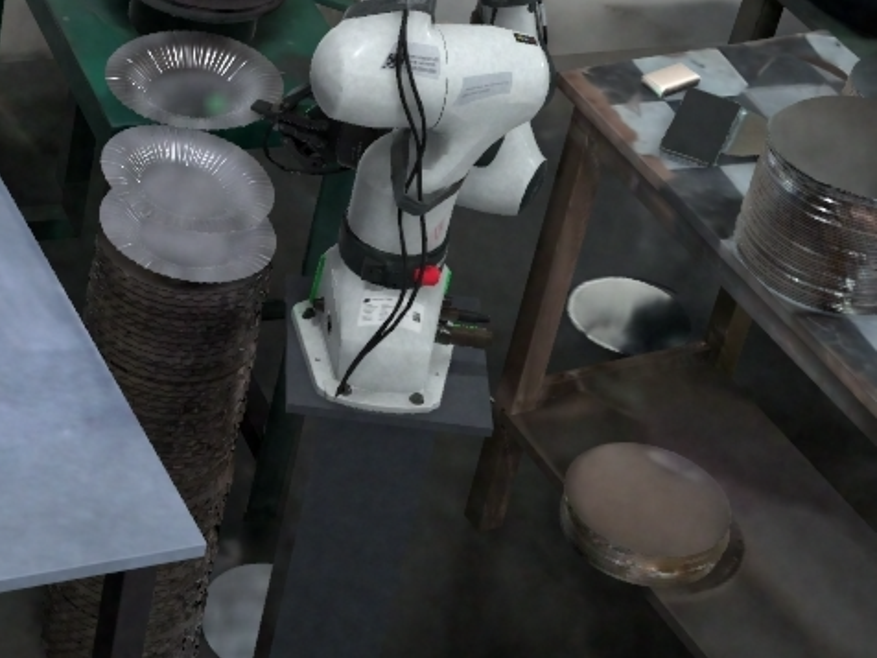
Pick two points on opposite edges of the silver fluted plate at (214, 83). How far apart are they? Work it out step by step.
True size: about 21.6 cm
Edge pixels: (106, 81), (281, 81)
Size in pixels = 281 - 106 = 175 px
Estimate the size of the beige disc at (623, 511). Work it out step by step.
True size: about 22.8 cm
Edge pixels: (562, 501), (729, 529)
Size in pixels = sqrt((729 - 562)^2 + (529 - 501)^2) = 169 px
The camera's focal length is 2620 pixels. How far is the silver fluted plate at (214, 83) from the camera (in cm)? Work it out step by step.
Depth = focal length * true size / size in pixels = 2620 * 21.6 / 175 = 323.4 cm
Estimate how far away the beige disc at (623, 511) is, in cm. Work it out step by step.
Depth = focal length * true size / size in pixels = 2620 * 22.8 / 169 = 353.5 cm
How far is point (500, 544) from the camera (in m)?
3.903
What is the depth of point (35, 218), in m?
4.065
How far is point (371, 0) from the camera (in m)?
2.709
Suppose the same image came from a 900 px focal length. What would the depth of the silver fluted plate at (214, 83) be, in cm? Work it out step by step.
Depth = focal length * true size / size in pixels = 900 * 21.6 / 175 = 111.1 cm
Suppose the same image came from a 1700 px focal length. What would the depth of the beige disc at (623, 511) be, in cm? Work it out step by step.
Depth = focal length * true size / size in pixels = 1700 * 22.8 / 169 = 229.3 cm
